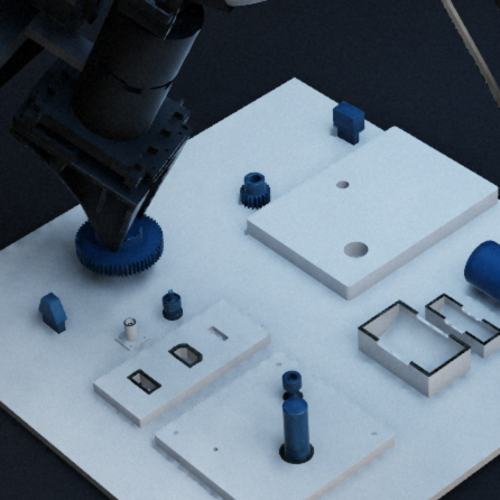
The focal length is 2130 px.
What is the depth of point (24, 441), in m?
1.405
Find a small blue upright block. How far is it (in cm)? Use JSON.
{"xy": [58, 315], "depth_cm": 146.2}
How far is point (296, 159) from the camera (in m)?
1.594
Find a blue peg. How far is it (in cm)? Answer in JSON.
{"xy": [301, 447], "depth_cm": 134.3}
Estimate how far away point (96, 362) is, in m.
1.446
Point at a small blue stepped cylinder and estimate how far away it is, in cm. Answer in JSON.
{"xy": [174, 308], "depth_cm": 146.5}
